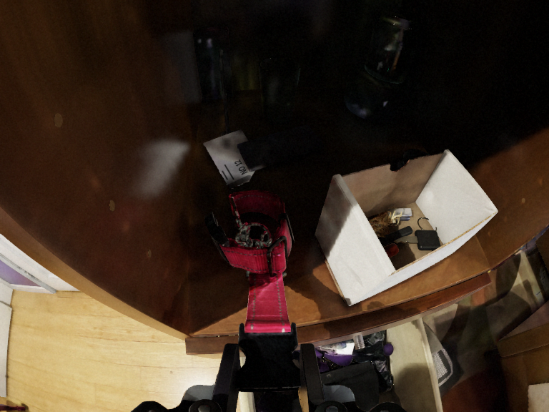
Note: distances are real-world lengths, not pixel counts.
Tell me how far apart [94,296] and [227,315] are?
0.421 ft

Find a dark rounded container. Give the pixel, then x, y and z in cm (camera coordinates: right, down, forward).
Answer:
[382,105], at (16.1, -15.0, 33.6)

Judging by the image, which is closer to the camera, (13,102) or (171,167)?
(13,102)

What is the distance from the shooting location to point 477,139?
0.751 feet

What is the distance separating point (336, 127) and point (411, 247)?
0.202m

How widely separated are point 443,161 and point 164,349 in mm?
1379

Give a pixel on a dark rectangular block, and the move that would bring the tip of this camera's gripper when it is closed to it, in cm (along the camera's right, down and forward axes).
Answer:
(277,148), offset (0.6, -14.8, 19.4)

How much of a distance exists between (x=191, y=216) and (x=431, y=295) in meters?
0.267

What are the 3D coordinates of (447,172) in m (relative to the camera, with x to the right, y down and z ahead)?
(0.174, -0.033, 0.212)

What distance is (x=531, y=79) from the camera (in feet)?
0.431

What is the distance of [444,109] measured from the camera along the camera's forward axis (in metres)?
0.276

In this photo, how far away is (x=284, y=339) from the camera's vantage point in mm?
119

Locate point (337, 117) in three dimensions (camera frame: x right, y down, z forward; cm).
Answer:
(9.8, -13.6, 36.7)

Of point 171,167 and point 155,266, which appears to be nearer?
point 155,266

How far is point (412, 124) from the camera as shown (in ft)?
1.167

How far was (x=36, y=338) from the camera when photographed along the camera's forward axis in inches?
37.69

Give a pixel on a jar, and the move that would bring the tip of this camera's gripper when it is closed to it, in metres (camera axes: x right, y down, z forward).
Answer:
[382,61], offset (0.159, -0.286, 0.190)

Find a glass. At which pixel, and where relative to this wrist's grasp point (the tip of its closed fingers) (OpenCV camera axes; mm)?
(274, 76), offset (2, -234, 167)

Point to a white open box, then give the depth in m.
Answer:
(349, 243), 0.176 m

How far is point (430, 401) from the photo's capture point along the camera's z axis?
26.3 cm

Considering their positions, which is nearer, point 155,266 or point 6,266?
point 155,266

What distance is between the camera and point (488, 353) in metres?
0.954
